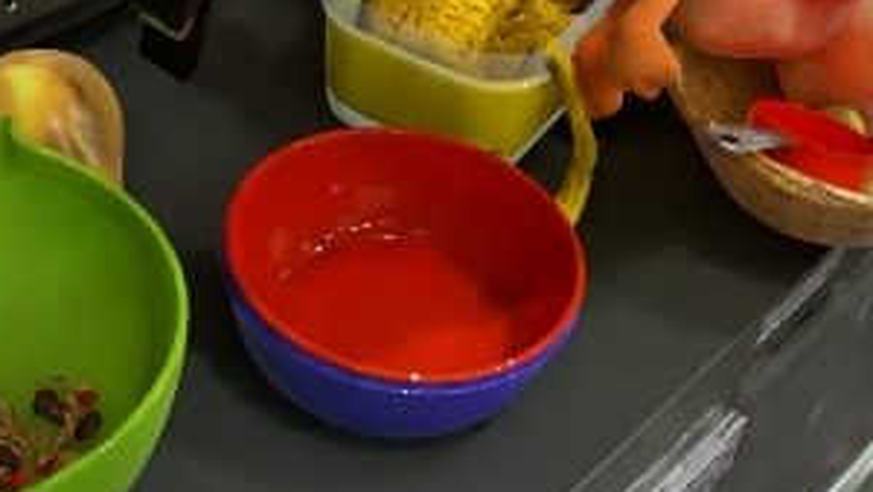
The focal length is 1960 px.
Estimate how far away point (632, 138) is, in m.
0.94
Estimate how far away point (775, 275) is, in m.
0.87
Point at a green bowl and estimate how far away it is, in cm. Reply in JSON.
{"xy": [100, 292], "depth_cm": 71.1}
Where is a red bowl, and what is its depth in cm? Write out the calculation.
Location: (481, 272)
Opposite edges: (224, 256), (581, 256)
Apparent span = 581 - 224 = 357 px
True span ~ 14.0 cm
Depth = focal length * true span / apparent span = 1960 * 14.0 / 357 = 76.9 cm
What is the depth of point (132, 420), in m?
0.60
